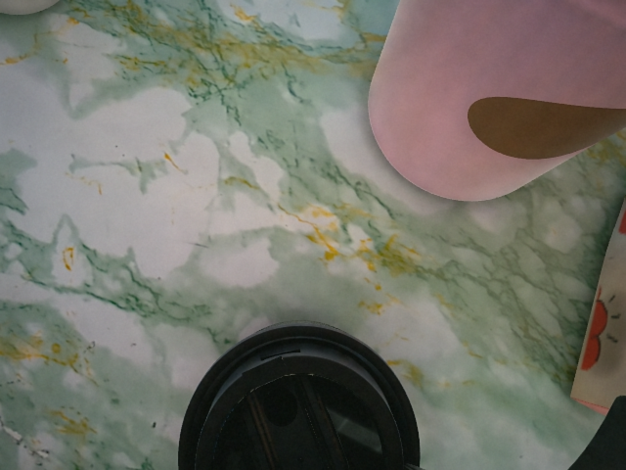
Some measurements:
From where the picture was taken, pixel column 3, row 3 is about 0.22 m away.
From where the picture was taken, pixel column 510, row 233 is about 0.22 m away.
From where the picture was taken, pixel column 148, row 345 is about 0.21 m away.
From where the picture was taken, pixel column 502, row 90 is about 0.13 m away.
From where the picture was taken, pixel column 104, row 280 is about 0.21 m away.
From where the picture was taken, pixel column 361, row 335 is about 0.21 m away.
